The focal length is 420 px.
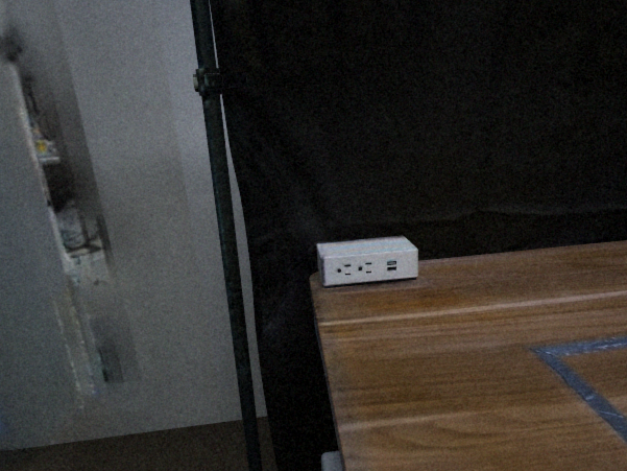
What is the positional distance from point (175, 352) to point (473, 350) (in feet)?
4.102

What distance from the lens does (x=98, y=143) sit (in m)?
1.232

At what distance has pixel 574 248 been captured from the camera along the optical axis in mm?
683

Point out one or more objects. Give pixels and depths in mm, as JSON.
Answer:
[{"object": "white power socket box", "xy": [389, 267], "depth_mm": 595}]

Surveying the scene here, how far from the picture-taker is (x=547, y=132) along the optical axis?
0.613m

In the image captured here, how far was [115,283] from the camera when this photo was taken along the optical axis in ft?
4.471

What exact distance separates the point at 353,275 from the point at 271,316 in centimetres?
13.6

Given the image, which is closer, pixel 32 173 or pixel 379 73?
pixel 379 73

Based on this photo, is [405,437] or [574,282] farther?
[574,282]

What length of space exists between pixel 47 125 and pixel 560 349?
4.421 ft

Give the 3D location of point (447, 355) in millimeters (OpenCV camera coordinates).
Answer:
(137, 123, 426)

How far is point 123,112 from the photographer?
3.983 ft

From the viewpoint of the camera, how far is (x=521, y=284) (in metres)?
0.569

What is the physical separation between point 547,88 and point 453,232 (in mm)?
241

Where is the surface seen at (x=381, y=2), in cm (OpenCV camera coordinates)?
(8.4, -29.0, 52.4)

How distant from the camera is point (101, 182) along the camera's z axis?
126.5 centimetres

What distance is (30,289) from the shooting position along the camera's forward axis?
1.338 meters

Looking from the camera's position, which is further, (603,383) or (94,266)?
(94,266)
